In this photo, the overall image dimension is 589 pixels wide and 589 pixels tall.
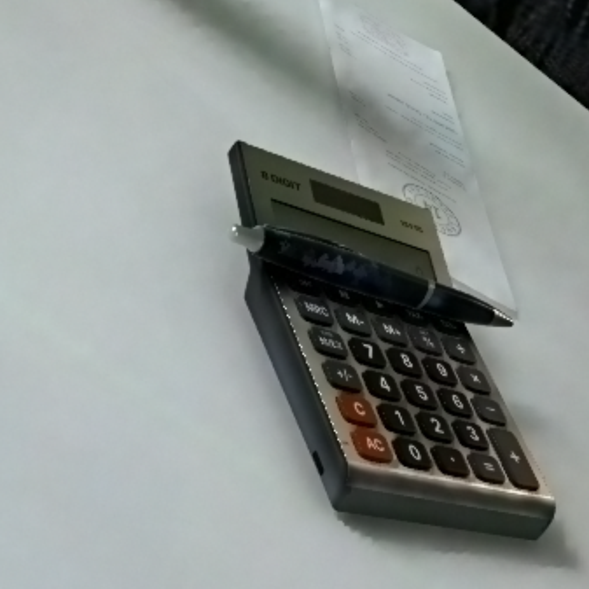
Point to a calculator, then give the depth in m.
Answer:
(346, 378), 0.436 m

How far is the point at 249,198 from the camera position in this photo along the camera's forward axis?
0.472 meters

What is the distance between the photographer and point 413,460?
1.403 feet

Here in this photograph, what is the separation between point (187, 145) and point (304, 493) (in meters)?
0.171

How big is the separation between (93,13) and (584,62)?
0.828 m

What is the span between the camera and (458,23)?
2.906ft

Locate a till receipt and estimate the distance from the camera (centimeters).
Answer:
(409, 166), 64.7 centimeters

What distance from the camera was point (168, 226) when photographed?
1.557 feet

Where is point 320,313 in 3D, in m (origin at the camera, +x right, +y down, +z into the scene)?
(0.009, 0.006, 0.454)

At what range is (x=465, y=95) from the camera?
0.787m

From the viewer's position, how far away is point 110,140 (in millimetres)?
493

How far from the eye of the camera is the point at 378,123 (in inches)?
26.08

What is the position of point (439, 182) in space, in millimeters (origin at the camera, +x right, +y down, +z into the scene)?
(70, -54, 655)

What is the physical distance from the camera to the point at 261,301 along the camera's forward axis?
45.5cm
